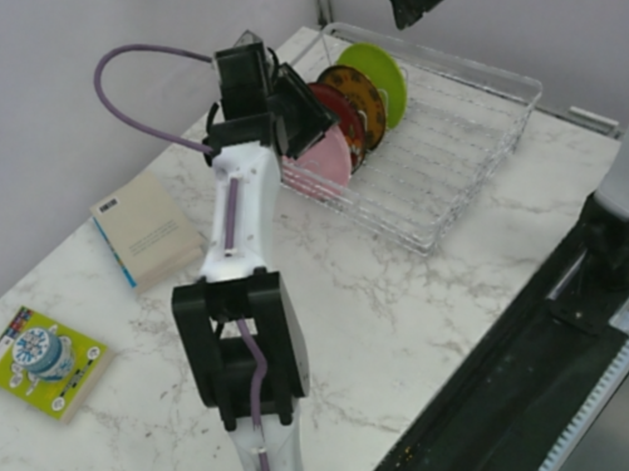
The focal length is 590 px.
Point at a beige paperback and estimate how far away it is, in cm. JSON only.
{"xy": [168, 234], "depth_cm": 97.4}
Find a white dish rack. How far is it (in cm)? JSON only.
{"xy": [472, 177], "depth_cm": 80.0}
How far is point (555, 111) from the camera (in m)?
0.998
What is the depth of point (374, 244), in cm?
92.5
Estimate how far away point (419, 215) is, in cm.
93.3
